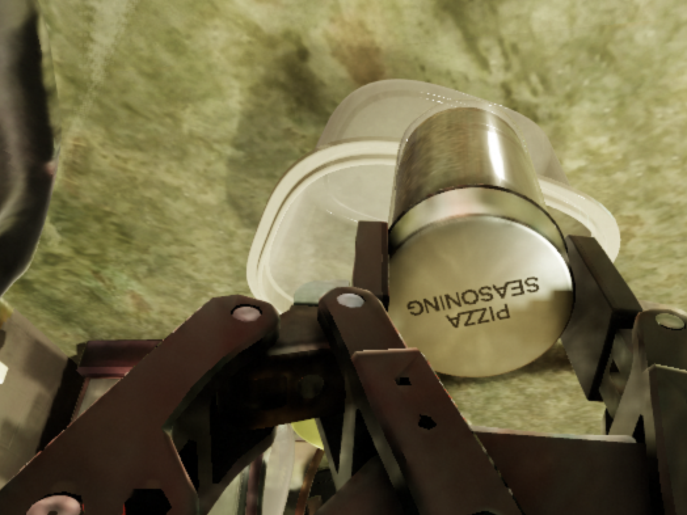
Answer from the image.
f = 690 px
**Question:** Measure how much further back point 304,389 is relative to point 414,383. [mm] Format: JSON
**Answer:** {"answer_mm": 30}

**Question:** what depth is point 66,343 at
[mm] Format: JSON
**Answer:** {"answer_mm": 705}

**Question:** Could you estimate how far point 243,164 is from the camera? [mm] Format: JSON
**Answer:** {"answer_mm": 457}

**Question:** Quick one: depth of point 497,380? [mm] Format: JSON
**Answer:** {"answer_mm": 685}

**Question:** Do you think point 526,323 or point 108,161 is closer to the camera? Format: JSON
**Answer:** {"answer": "point 526,323"}

